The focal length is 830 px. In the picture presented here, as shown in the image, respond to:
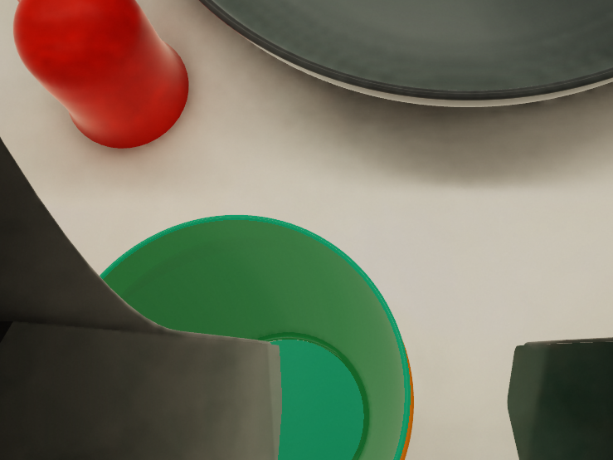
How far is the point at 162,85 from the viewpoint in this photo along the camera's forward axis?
28.5 centimetres

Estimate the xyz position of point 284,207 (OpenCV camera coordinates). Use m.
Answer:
(-0.008, -0.008, 0.285)

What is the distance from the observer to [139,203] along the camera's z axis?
0.963 feet

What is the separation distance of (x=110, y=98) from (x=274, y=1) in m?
0.072

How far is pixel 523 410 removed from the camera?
0.110m

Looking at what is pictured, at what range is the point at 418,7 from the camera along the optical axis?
292 millimetres

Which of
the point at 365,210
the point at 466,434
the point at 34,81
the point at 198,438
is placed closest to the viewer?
the point at 198,438

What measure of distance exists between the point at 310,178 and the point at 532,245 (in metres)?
0.078

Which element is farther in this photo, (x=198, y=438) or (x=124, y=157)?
(x=124, y=157)

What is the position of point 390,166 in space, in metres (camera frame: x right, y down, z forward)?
(0.029, -0.022, 0.284)

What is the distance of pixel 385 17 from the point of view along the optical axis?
11.53 inches

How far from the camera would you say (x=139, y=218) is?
0.292m

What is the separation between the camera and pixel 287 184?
287mm

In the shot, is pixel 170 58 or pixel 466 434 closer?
pixel 466 434

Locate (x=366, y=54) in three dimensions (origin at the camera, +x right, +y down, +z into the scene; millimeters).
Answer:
(21, -61, 289)

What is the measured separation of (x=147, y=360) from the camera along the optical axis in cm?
4.8

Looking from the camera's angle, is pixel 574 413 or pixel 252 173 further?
pixel 252 173

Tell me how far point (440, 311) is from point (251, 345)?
0.617ft

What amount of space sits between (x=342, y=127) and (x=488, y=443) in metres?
0.116

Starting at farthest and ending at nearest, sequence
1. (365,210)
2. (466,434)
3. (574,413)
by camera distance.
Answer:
(365,210), (466,434), (574,413)

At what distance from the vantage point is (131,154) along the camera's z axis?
30.0cm

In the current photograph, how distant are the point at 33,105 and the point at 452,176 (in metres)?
0.156

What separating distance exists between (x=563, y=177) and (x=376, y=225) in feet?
0.211
